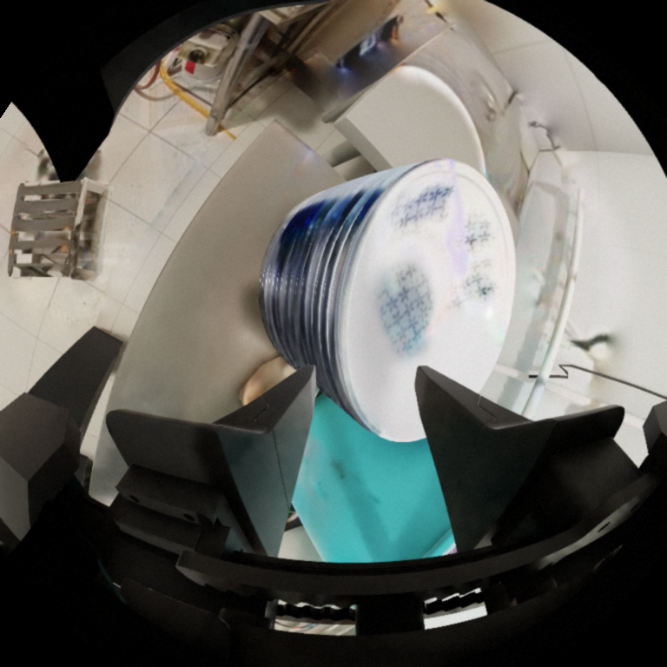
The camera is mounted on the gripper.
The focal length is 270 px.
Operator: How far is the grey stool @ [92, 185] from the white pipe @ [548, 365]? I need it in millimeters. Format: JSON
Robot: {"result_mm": 1278}
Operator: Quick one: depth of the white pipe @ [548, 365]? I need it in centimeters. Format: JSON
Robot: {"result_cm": 39.2}
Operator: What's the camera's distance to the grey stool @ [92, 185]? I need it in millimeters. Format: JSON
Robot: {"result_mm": 531}
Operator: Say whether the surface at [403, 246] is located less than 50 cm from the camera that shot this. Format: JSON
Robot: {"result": true}
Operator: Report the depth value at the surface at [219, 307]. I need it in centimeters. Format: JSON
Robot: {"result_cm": 31.0}
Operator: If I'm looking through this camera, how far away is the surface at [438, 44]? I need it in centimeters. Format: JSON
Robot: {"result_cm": 29.7}
